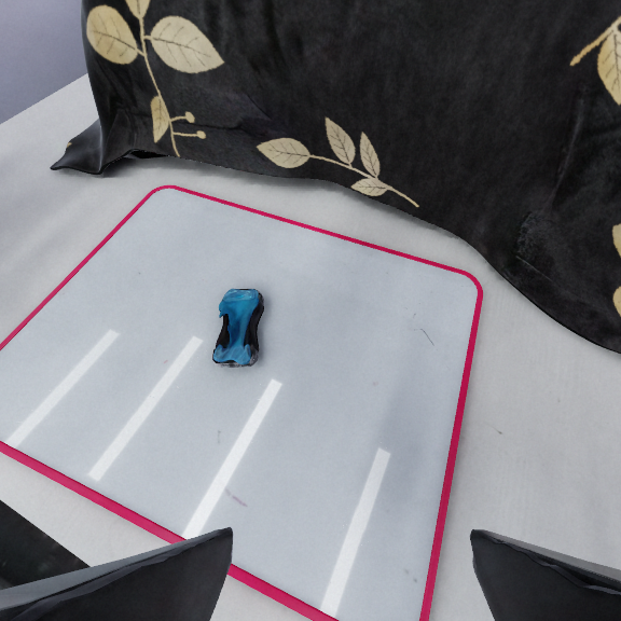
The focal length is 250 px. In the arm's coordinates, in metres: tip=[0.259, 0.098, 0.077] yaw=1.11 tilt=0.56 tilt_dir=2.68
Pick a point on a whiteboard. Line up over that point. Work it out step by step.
Whiteboard: pixel (272, 443)
Spot straight below the gripper: (349, 463)
Gap right in the picture ≈ -0.063 m
Gap up in the picture ≈ 0.014 m
Picture right, in the arm's axes = (cos(yaw), sin(yaw)) = (cos(1.11), sin(1.11)) = (0.445, 0.896)
Picture up, in the arm's axes = (-sin(yaw), cos(yaw)) = (-0.896, 0.445)
Move = gap right * picture right + gap up * picture up = -0.063 * (0.445, 0.896) + 0.014 * (-0.896, 0.445) = (-0.041, -0.050) m
New position = tip + move = (0.259, 0.098) + (-0.041, -0.050) = (0.218, 0.048) m
Distance to move = sqrt((-0.041)^2 + (-0.050)^2) = 0.065 m
Lined up already (within 0.02 m)? 0.065 >= 0.02, so no
